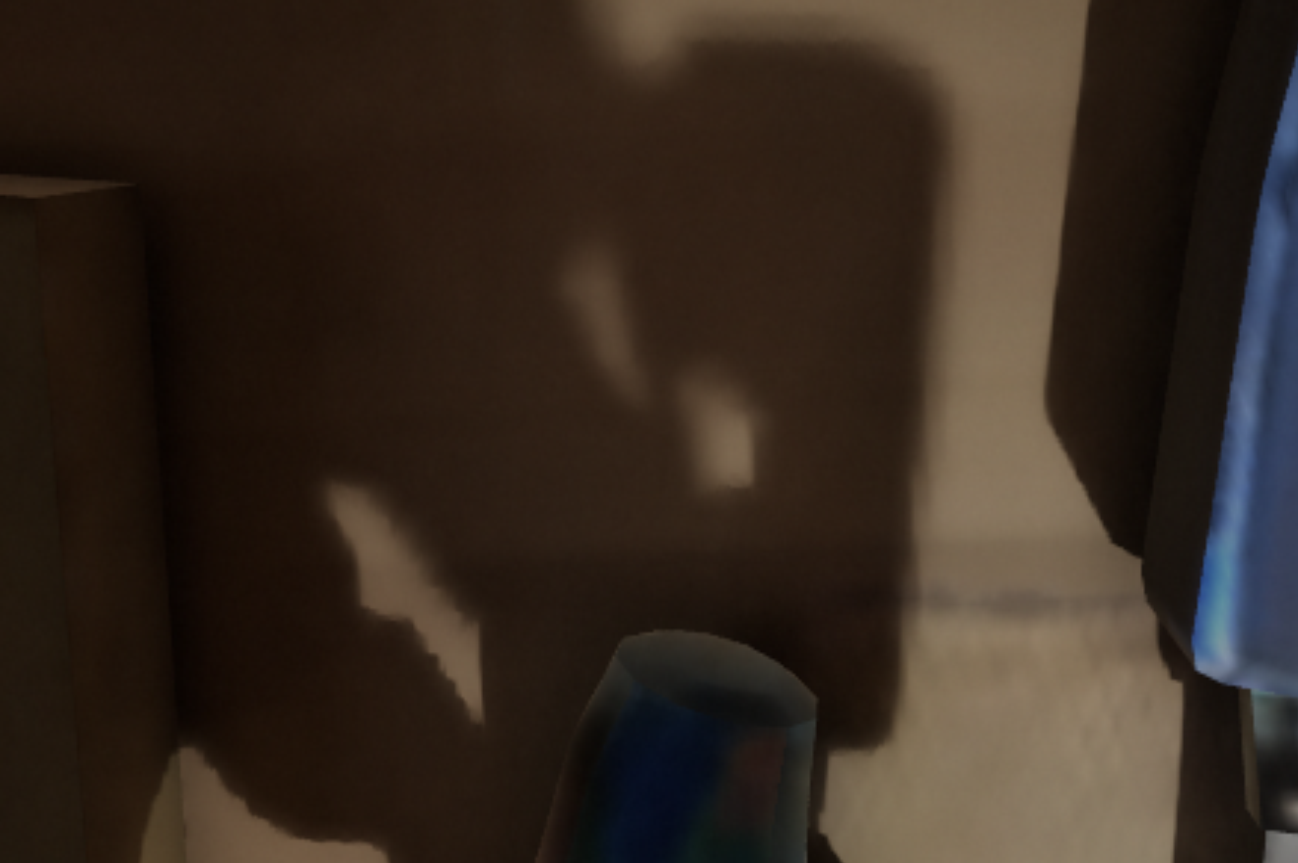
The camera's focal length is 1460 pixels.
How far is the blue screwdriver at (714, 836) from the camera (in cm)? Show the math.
True span ~ 2.4 cm
Edges: (544, 833), (806, 839)
Apparent span = sqrt((806 - 544)**2 + (839 - 833)**2) = 262 px
Depth = focal length * true span / apparent span = 1460 * 2.4 / 262 = 13.4 cm
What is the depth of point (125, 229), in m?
0.141
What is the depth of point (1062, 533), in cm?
15.0
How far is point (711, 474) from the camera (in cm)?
14.9
